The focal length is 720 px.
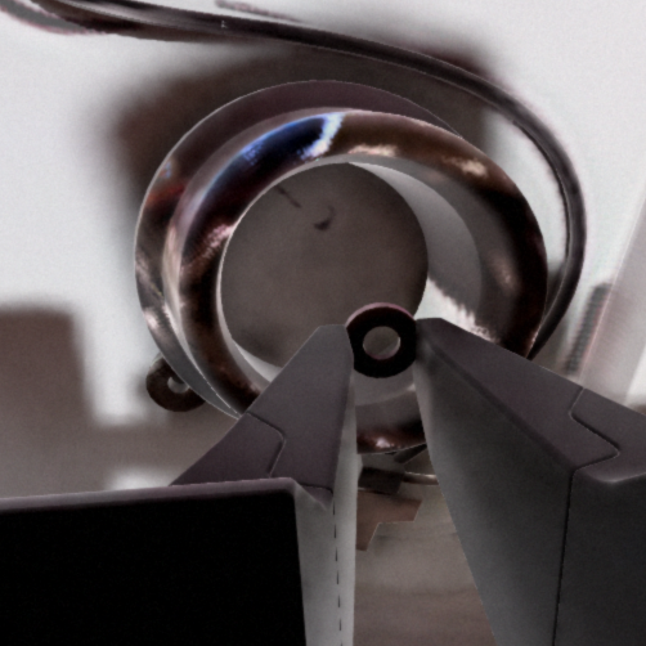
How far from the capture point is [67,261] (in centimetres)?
14.5

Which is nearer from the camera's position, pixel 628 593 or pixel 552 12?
pixel 628 593

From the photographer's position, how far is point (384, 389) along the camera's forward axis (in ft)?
0.469

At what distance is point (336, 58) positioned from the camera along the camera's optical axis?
13.1 cm

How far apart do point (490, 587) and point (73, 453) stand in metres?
0.110

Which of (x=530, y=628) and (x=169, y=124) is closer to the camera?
(x=530, y=628)

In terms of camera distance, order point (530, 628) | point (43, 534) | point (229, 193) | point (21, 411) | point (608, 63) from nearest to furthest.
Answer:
point (43, 534)
point (530, 628)
point (229, 193)
point (608, 63)
point (21, 411)

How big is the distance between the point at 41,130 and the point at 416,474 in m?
0.108

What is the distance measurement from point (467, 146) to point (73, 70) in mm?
72

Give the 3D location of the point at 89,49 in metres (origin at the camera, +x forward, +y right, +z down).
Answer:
(0.128, -0.042, -0.049)

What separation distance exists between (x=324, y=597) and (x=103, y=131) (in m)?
0.107

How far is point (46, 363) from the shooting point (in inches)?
6.09

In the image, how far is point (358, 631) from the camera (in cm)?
17.1

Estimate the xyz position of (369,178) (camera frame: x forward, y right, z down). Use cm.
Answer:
(14.1, 0.9, -2.8)

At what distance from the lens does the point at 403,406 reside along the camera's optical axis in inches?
5.36

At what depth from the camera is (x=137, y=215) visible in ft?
0.465

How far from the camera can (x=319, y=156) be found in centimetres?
11.1
